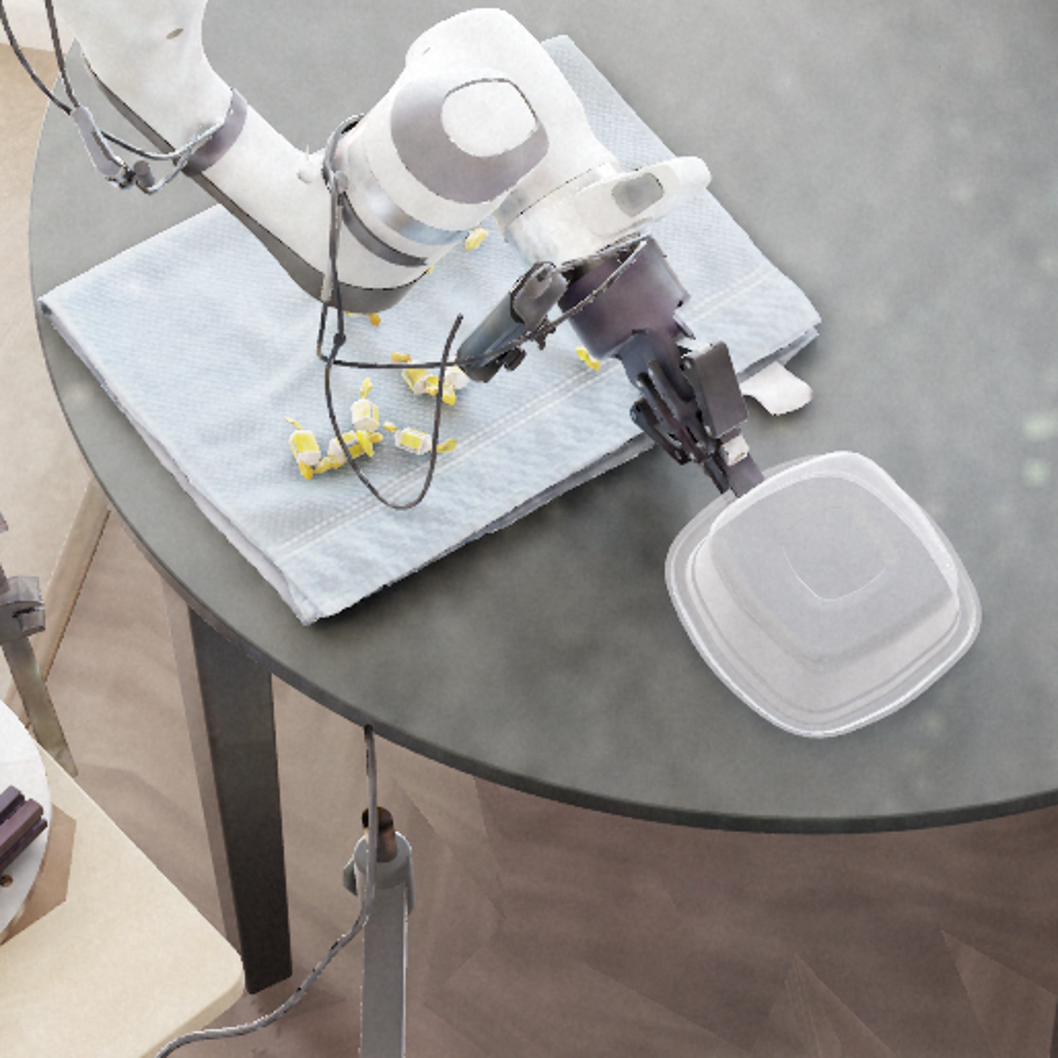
**Question:** Does the clear container at <812, 655> fit in 0.34 meters of space side to side? Write 1 for yes and 0 for no.
**Answer:** 1

**Question:** Camera distance of the clear container at <812, 655>? Use a full sentence.
**Answer:** The depth of the clear container at <812, 655> is 1.95 meters.

